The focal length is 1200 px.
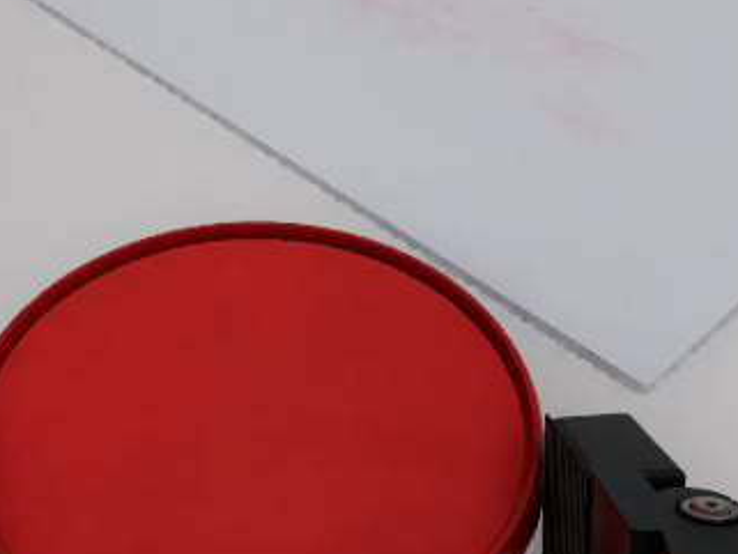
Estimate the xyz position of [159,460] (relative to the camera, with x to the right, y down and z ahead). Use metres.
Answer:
(-0.022, 0.019, 0.126)

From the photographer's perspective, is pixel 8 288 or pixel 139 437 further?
pixel 8 288

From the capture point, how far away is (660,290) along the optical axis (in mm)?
182

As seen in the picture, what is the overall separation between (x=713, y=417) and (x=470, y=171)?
0.192 ft

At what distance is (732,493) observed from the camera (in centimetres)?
15.8

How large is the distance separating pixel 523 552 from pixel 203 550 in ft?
0.106

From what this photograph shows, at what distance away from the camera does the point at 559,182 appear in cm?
20.0

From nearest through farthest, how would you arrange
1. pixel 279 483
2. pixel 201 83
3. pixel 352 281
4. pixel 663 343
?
pixel 279 483
pixel 352 281
pixel 663 343
pixel 201 83

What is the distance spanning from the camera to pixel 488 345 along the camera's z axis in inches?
5.60

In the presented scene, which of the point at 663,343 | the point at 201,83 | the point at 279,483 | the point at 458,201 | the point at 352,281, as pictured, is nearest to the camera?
the point at 279,483

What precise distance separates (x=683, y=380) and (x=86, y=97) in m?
0.115

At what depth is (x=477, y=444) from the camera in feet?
0.427

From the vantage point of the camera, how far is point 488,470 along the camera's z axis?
12.8 centimetres

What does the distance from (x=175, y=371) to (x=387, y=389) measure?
24 millimetres

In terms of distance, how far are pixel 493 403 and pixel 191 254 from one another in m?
0.043

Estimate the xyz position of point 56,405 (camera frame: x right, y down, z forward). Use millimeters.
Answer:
(-34, 14, 131)

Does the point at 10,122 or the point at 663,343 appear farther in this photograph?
the point at 10,122

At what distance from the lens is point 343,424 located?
0.429 feet

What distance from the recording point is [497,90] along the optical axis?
0.220 m

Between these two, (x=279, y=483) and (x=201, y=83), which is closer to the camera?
(x=279, y=483)

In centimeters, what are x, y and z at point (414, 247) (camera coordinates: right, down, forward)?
(0.7, -0.5, 19.0)

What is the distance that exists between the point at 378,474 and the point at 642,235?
0.082m

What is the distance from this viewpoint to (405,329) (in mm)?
143
